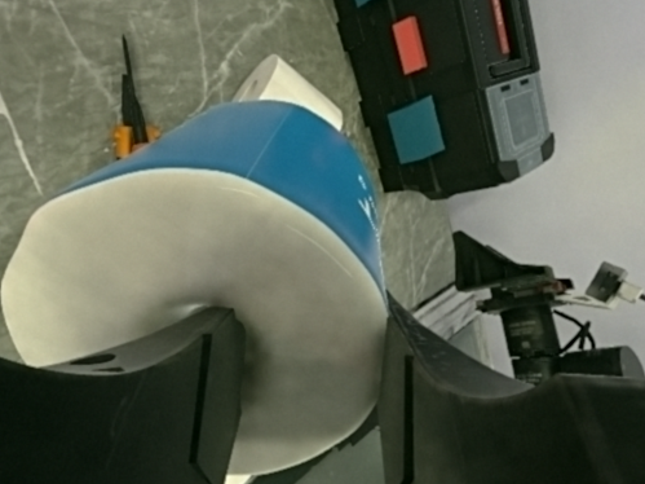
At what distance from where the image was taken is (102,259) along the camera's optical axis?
4.06 inches

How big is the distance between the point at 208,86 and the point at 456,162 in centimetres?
33.0

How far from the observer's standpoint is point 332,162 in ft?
0.462

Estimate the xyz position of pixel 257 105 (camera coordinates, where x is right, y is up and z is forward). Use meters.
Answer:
(-0.025, 0.055, 0.162)

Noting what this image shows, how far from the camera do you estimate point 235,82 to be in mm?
513

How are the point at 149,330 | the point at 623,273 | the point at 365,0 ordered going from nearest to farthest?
the point at 149,330
the point at 623,273
the point at 365,0

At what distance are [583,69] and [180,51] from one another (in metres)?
0.566

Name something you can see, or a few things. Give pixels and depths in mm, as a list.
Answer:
- black toolbox (419, 70): 509 mm
- paper towel roll (122, 245): 101 mm

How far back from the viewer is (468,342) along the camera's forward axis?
0.803 m

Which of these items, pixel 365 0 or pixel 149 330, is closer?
pixel 149 330

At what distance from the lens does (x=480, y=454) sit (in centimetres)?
4.7

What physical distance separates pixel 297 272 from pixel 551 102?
0.681 meters

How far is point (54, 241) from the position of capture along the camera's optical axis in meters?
0.101

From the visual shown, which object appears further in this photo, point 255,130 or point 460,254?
point 460,254

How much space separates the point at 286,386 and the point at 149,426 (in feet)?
0.188

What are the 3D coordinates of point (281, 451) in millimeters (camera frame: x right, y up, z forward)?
(-13, -68, 135)

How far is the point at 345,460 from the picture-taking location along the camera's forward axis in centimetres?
62.3

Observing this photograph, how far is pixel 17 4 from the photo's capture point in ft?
1.272
